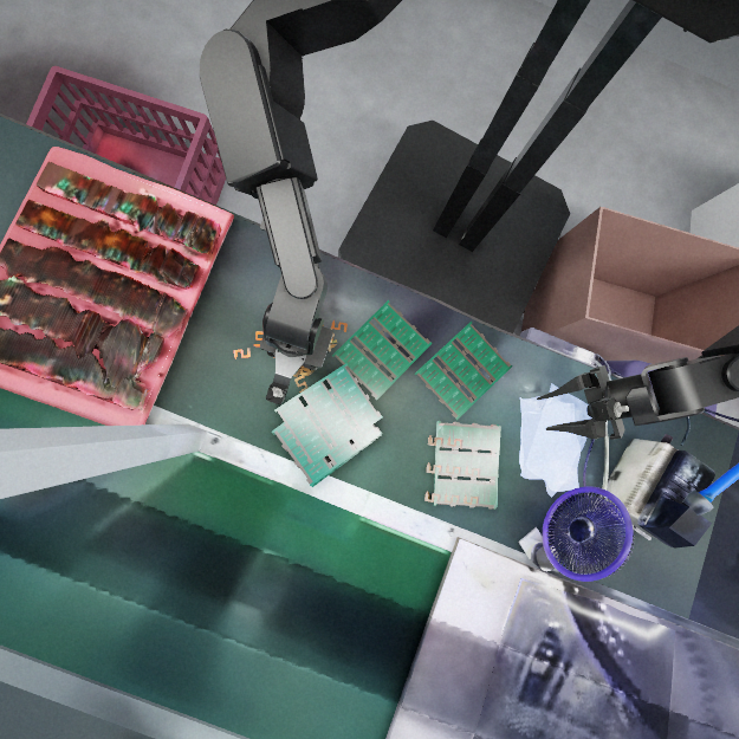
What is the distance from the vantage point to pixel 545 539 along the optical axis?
68.4cm

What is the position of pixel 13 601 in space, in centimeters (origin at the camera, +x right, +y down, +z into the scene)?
(-57.8, 37.6, 68.9)

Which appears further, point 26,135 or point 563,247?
point 563,247

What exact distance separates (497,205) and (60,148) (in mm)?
932

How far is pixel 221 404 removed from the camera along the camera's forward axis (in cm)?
74.9

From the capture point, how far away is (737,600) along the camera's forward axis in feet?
2.593

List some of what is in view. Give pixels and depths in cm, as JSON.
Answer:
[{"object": "white rail", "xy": [277, 471], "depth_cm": 74.2}, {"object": "grey post", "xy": [67, 453], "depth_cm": 34.5}, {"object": "purple desk fan", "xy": [582, 542], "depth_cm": 63.0}, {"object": "red tray", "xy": [99, 408], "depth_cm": 69.6}]

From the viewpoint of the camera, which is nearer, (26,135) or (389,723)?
(389,723)

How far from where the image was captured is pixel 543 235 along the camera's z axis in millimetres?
1385

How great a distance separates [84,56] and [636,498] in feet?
7.273

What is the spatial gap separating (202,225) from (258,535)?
0.543m

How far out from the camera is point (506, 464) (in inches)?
30.78

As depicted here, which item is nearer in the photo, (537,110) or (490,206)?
(490,206)

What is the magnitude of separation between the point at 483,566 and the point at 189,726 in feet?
1.775

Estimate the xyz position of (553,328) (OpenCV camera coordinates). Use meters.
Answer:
(0.584, -0.131, 1.352)

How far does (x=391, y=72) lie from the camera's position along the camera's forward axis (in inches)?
66.21

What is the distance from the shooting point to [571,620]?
0.731m

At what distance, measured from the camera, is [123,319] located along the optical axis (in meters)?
0.706
